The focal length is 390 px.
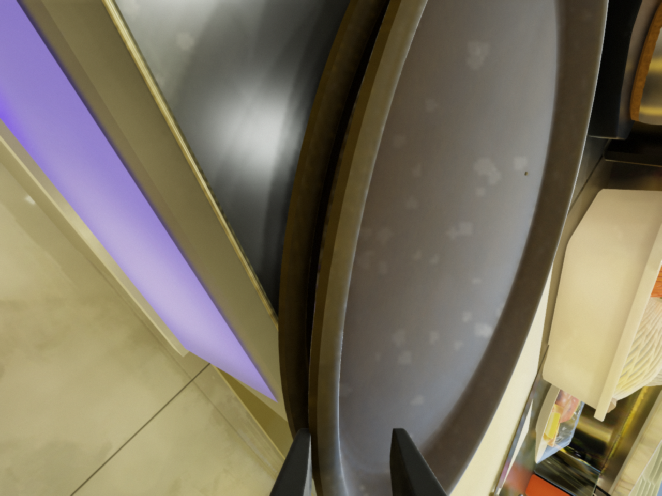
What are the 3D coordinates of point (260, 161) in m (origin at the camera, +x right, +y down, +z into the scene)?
(-0.022, -0.027, 0.121)

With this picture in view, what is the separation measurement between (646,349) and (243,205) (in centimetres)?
70.7

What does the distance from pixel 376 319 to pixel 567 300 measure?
0.563 meters

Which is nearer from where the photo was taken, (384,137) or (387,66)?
(387,66)

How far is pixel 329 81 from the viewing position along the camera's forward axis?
0.330 feet

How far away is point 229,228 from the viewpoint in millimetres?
119

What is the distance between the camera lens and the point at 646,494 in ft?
3.358

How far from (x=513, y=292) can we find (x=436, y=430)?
150 mm

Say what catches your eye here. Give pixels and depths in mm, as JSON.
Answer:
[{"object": "fruit plate", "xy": [566, 416], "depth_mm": 803}, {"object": "white fruit box", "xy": [596, 309], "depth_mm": 567}]

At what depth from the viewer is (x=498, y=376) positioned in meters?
0.325

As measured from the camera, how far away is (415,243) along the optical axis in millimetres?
164

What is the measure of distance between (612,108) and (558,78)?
0.571 ft

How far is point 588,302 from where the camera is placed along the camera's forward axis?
1.872 ft

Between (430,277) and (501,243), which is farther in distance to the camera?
(501,243)

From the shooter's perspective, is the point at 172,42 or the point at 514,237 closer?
the point at 172,42

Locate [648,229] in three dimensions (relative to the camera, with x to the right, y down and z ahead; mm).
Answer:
(431, -26, 526)

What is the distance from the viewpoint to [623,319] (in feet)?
1.781

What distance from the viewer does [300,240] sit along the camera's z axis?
10.7 cm
